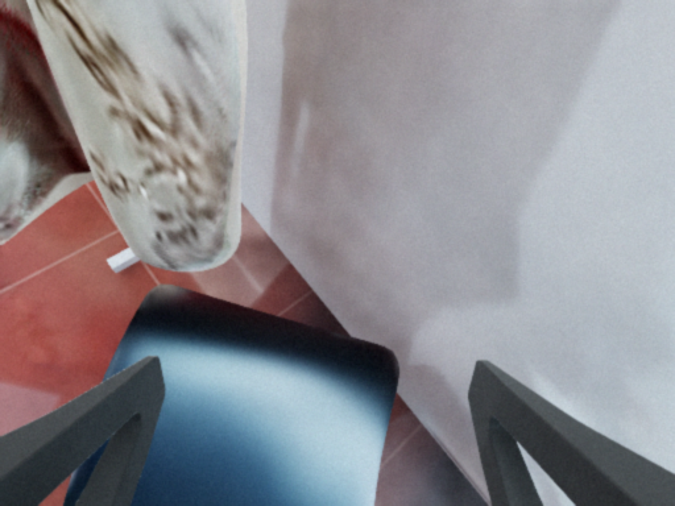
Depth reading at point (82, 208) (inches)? I'd estimate 39.6 inches.
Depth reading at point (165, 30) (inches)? I'd estimate 10.3 inches.
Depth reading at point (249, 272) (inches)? I'd estimate 40.1 inches.
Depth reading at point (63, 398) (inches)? I'd estimate 32.9 inches.
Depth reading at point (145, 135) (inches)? I'd estimate 13.9 inches.
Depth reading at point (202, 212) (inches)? I'd estimate 16.9 inches.
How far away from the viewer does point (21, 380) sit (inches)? 32.8 inches or so.
